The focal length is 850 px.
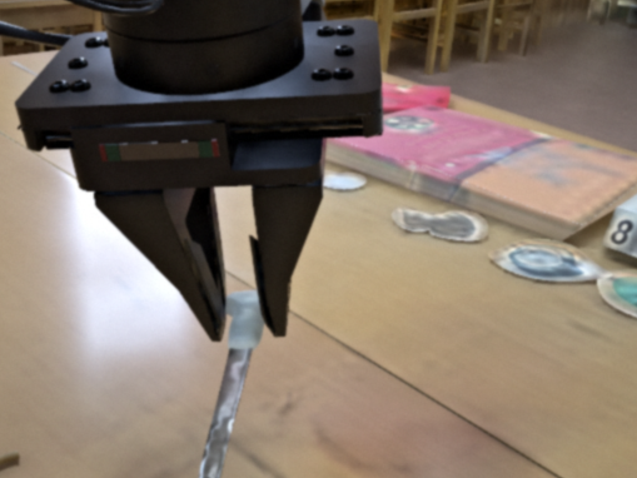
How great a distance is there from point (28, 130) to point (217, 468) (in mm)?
108

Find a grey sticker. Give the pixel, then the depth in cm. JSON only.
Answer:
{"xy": [459, 220], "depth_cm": 59.2}

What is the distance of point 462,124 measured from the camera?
740 mm

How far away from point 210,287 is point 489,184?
0.37 meters

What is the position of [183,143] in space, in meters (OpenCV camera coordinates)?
(-0.037, -0.026, 0.236)

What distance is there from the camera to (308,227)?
0.25m

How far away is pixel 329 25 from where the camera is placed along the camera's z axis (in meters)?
0.28

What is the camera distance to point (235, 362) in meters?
0.28

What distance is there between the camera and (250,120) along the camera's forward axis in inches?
9.21

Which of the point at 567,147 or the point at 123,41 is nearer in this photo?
the point at 123,41

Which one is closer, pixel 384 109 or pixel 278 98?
pixel 278 98

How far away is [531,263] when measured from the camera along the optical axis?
535 millimetres

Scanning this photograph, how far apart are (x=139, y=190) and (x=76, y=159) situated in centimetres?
1.9

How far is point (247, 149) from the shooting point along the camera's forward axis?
25.1cm

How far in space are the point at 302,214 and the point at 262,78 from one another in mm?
41

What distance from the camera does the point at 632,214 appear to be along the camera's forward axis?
0.54 m

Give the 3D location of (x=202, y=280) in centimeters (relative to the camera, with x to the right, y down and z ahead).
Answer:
(-3.8, 1.4, 27.5)

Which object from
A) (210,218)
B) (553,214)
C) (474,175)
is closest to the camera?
(210,218)
